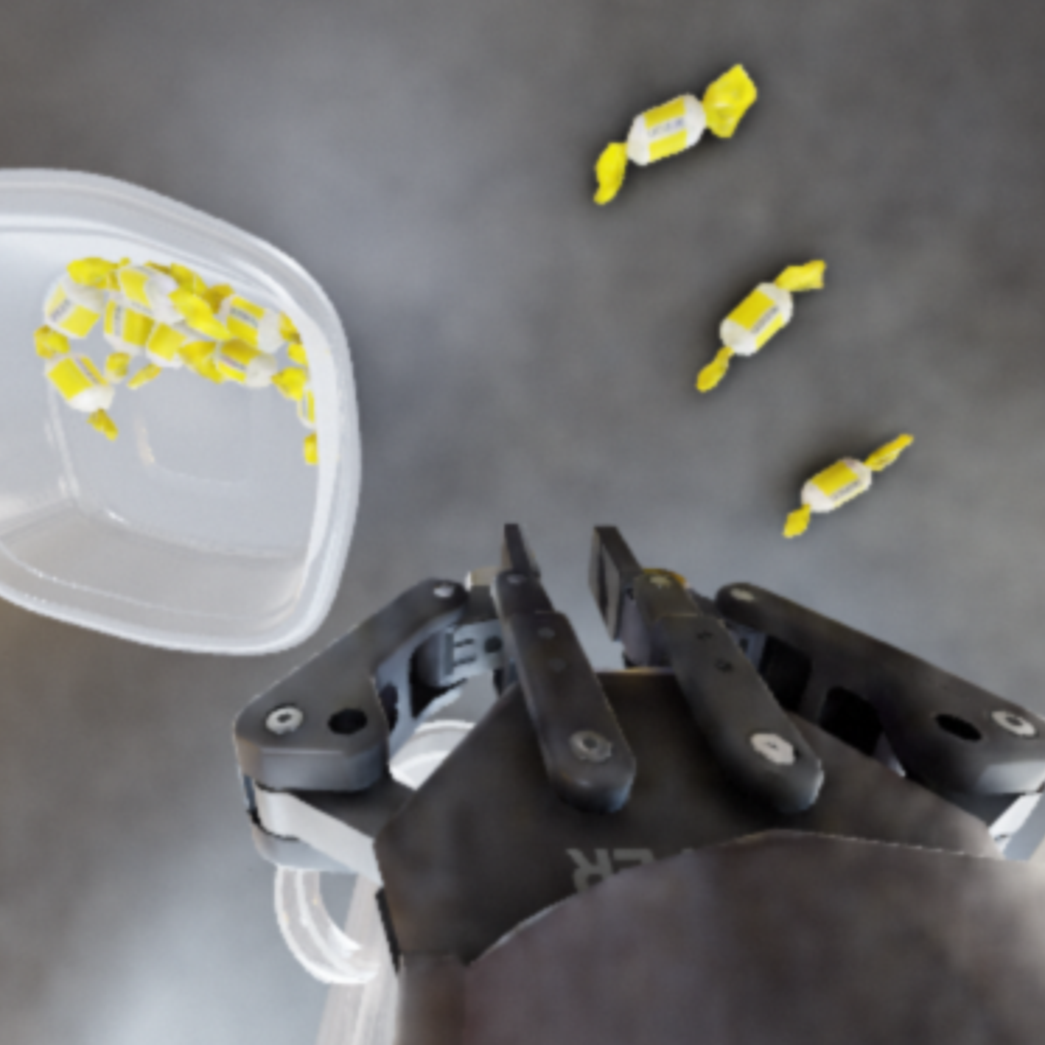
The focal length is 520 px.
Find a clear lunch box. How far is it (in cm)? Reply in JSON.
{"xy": [245, 525], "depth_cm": 26.5}
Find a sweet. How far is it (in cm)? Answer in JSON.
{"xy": [690, 119], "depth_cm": 17.9}
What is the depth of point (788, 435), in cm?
23.1
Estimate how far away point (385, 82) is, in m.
0.19
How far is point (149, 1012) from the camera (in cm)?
46.1
